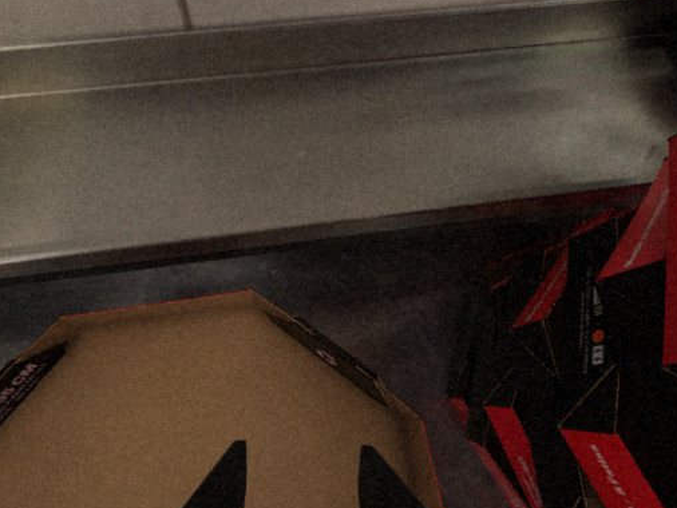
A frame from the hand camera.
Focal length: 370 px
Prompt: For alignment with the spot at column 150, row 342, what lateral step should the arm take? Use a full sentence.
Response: The TCP must translate sideways to align with the spot at column 150, row 342, by 123 mm left.

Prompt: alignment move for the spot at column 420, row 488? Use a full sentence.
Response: The horizontal and vertical correction to target the spot at column 420, row 488 is 88 mm right and 162 mm down.

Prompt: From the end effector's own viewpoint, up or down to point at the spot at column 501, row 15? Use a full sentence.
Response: As shown by the wrist cam, the gripper reaches the spot at column 501, row 15 in aim by moving up.

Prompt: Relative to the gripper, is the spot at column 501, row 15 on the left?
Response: No

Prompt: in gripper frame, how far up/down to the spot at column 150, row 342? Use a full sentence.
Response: The up/down offset of the spot at column 150, row 342 from the tool axis, in the end effector's frame, is 81 mm down.

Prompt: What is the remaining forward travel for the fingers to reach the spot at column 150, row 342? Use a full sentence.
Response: Projected onto the approach axis, the distance from the fingertips to the spot at column 150, row 342 comes to 195 mm.

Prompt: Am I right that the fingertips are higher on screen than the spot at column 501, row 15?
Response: No.

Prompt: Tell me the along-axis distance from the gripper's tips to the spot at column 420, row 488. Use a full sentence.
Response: In the pointing direction, the distance still to close between the jaws and the spot at column 420, row 488 is 138 mm.

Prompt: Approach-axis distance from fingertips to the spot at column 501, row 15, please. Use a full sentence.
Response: The fingertips would come level with the spot at column 501, row 15 after a forward move of 303 mm.

